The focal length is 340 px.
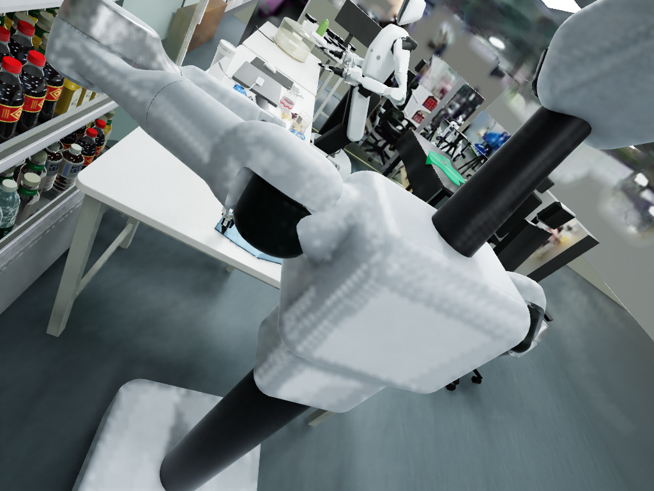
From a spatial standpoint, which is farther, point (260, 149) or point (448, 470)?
point (448, 470)

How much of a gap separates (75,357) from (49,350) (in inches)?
3.15

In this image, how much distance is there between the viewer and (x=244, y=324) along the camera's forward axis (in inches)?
68.14

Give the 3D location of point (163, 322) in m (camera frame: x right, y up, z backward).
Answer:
(-0.708, -0.332, -1.488)

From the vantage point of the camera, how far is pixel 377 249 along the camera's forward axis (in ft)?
1.145

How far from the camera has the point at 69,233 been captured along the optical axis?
131.2 centimetres

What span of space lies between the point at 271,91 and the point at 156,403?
1.551m

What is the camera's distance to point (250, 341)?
1.688m

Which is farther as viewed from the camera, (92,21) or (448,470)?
(448,470)

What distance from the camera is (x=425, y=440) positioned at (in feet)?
6.383

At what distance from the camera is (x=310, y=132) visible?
1853mm

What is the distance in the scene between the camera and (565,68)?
34.8cm

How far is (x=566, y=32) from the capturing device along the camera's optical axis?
360 mm

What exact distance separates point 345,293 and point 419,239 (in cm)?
10.1

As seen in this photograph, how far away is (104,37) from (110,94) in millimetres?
78

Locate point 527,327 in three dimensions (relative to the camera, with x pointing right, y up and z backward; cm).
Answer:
(25.8, -10.6, -44.3)

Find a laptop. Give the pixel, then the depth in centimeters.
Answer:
(246, 73), 180.8 centimeters

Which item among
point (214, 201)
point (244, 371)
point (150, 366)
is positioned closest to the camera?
point (214, 201)

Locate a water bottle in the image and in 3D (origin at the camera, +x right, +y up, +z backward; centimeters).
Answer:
(283,105), at (-18.3, 59.4, -145.9)
